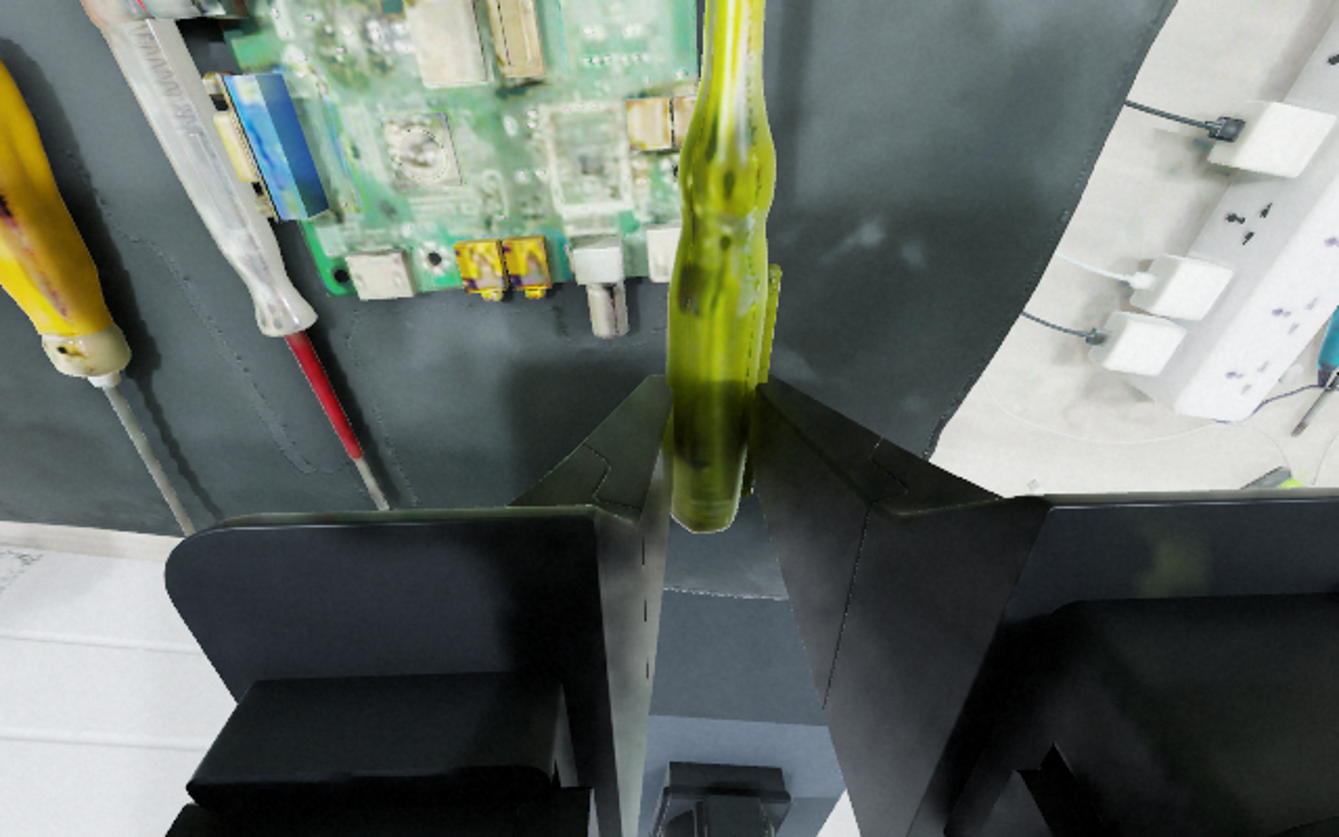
<question>Could you tell me the width of the white charger at pixel column 1168, row 296, in mm? Don't use digits.</question>
<answer>forty-five millimetres</answer>
<question>Compute the depth of the yellow handled screwdriver at pixel column 49, row 285 in camera coordinates. Use mm. Don't use digits.</question>
<answer>one hundred forty millimetres</answer>
<question>Length of the white charger at pixel column 1168, row 296 (longest side), in mm? Don't use digits.</question>
<answer>sixty-nine millimetres</answer>
<question>Tell me the distance from the viewpoint to the white charger at pixel column 1168, row 296. Use mm. Don't use digits.</question>
<answer>four hundred thirty-nine millimetres</answer>
<question>depth of the yellow screwdriver at pixel column 737, row 323
Use mm. Don't use digits.</question>
<answer>eighty-nine millimetres</answer>
